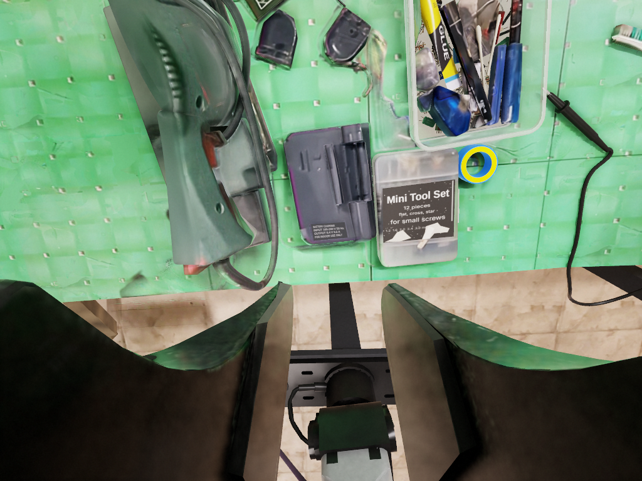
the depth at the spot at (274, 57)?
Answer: Maybe 36.5 centimetres.
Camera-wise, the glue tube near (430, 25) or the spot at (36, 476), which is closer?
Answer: The spot at (36, 476), by the look of it.
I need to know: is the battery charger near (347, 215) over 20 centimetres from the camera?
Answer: Yes.
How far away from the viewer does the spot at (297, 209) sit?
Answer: Roughly 39.0 centimetres.
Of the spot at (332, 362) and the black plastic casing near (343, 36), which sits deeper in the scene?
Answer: Probably the spot at (332, 362).
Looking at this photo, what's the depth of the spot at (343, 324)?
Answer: Somewhere near 58.6 centimetres.
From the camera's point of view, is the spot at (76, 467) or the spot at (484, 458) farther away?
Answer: The farther one is the spot at (484, 458).
